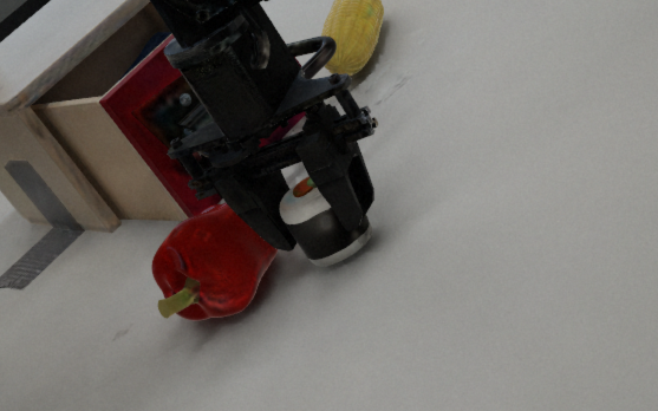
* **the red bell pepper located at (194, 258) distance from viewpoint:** 69 centimetres
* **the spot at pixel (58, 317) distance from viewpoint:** 84 centimetres
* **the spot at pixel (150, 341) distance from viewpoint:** 74 centimetres
